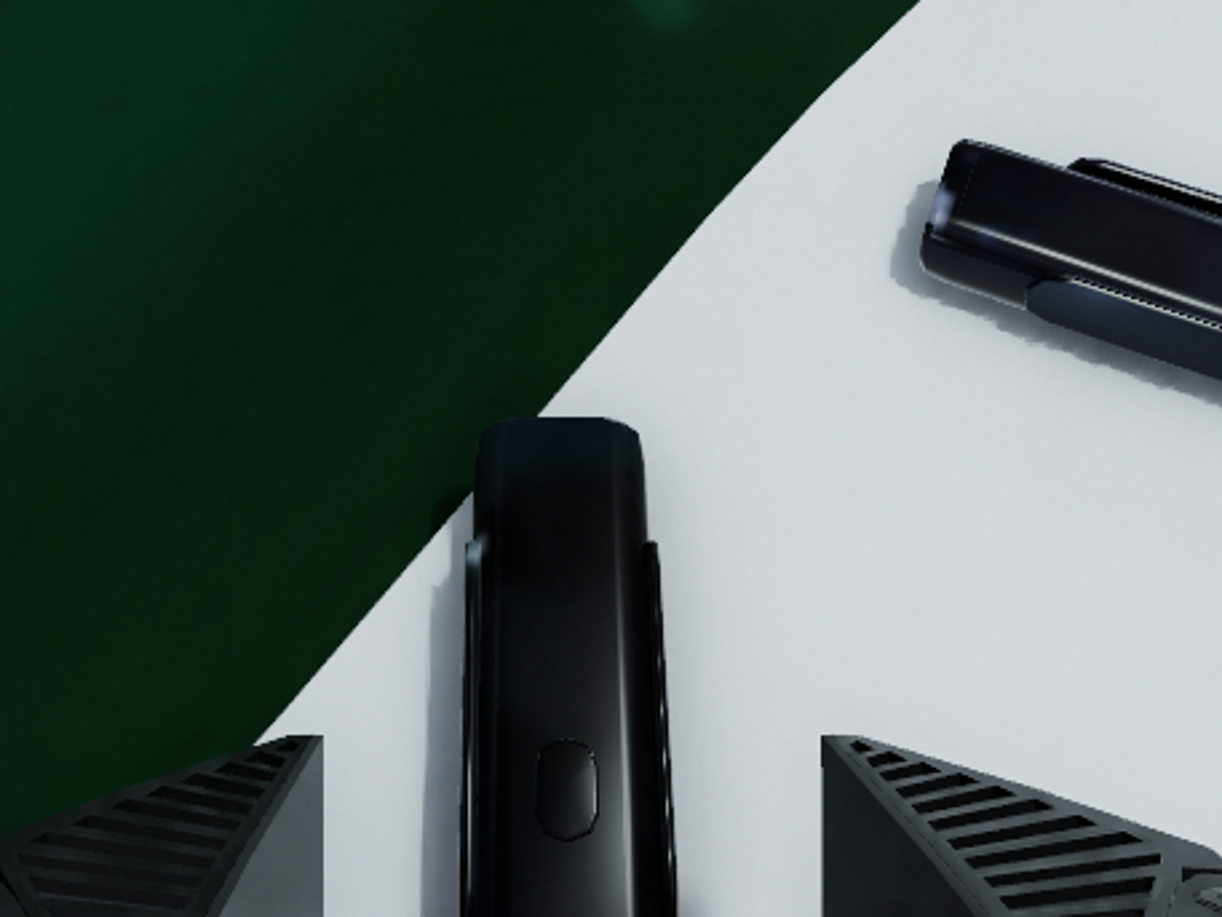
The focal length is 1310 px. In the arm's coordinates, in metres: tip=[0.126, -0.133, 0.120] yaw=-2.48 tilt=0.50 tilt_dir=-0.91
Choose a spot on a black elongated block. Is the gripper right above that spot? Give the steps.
Black elongated block: at (581, 763)
Going straight down, the gripper lands at: (564, 870)
Error right in the image ≈ 0.003 m
Error up in the image ≈ 0.014 m
Image right, in the arm's axes = (cos(yaw), sin(yaw)) = (cos(-2.48), sin(-2.48)) = (-0.789, -0.614)
Image up, in the arm's axes = (-sin(yaw), cos(yaw)) = (0.614, -0.789)
Move = error right * image right + error up * image up = 0.003 * (-0.789, -0.614) + 0.014 * (0.614, -0.789) = (0.006, -0.013) m
Goal = tip + move = (0.126, -0.133) + (0.006, -0.013) = (0.132, -0.146) m
Distance to move = sqrt(0.006^2 + (-0.013)^2) = 0.014 m
Lined up (within 0.02 m)? 0.014 < 0.02, so yes
